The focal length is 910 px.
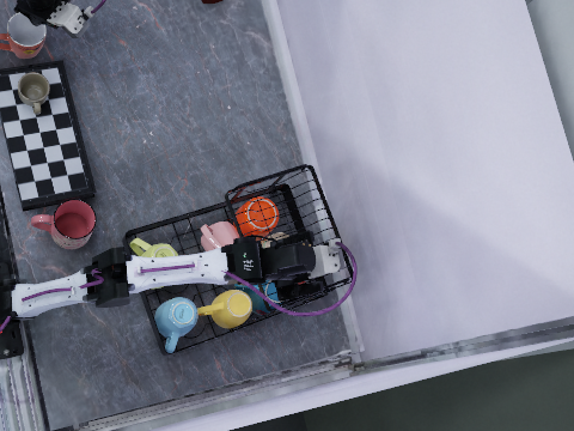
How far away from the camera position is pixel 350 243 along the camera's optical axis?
2143 millimetres

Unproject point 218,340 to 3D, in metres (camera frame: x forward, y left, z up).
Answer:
(2.056, 0.155, -0.282)

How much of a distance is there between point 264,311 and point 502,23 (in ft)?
2.887

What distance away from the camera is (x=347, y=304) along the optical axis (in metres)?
2.173

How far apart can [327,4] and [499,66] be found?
670 millimetres

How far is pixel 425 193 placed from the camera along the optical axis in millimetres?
1765

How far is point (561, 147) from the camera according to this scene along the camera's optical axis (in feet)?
4.431

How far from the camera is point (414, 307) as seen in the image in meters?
1.892

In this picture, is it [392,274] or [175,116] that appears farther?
[175,116]

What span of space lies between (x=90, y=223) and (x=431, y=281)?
0.748m

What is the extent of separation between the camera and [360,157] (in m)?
2.012

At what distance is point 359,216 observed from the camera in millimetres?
2071

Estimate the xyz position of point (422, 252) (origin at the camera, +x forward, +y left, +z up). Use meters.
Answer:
(1.816, -0.272, -0.073)

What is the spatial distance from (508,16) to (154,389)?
1.100m

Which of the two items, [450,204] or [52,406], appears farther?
[52,406]

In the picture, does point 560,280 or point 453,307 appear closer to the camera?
point 560,280

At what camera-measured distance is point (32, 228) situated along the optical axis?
1991 mm
